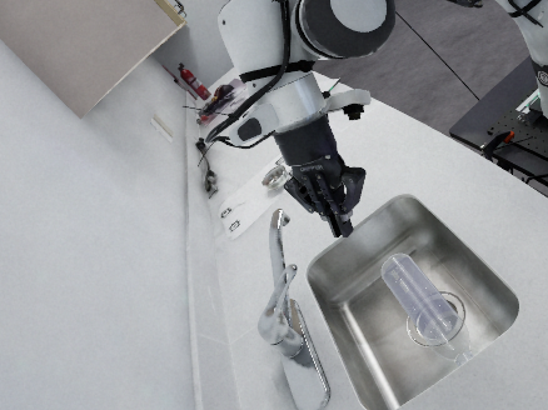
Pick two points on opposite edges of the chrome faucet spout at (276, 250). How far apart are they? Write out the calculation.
True span ≈ 12.5 cm
Opposite edges: (273, 279), (281, 209)
Apparent span = √((281 - 273)² + (279 - 209)²) = 70 px
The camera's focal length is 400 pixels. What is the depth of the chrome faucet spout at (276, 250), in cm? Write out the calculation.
Depth = focal length · true span / apparent span = 400 · 12.5 / 70 = 71.4 cm
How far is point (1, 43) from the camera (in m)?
0.730
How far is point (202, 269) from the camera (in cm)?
92.0
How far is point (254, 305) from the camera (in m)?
0.812
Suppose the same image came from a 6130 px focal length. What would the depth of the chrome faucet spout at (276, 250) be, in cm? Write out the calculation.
Depth = focal length · true span / apparent span = 6130 · 12.5 / 70 = 1094.6 cm
